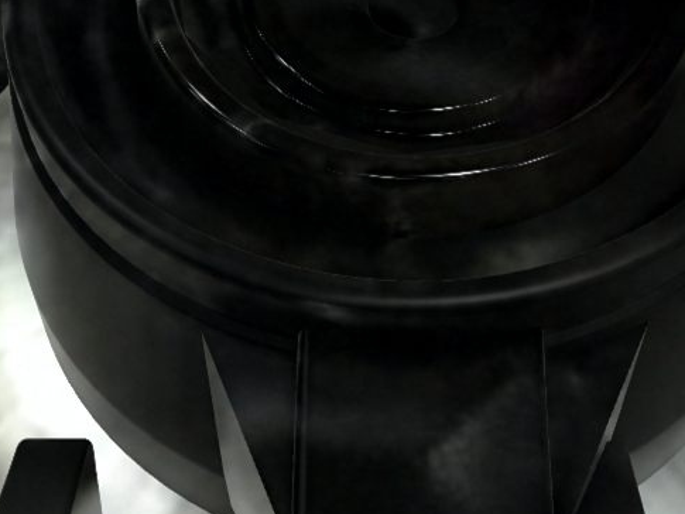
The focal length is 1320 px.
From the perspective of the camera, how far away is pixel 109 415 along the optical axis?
15.6 cm

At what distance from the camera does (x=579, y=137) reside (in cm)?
12.8

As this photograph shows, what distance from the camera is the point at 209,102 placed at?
0.428 ft

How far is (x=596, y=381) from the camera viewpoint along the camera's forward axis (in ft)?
0.42

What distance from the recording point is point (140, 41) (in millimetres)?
144

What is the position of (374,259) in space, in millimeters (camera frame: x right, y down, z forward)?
(3, 0, 131)

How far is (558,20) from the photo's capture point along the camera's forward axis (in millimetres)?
141

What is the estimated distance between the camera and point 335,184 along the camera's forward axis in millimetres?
127

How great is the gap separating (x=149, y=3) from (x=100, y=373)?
0.138 ft

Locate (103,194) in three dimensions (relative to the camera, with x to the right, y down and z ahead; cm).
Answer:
(-2.3, -0.6, 12.6)

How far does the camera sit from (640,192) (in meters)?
0.14

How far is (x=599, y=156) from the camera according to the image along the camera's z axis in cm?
13.1

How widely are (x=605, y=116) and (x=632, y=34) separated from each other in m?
0.02

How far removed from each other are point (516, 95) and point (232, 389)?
1.67 inches

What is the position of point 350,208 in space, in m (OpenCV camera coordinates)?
(0.001, -0.005, 0.130)

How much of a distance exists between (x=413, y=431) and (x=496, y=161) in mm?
27
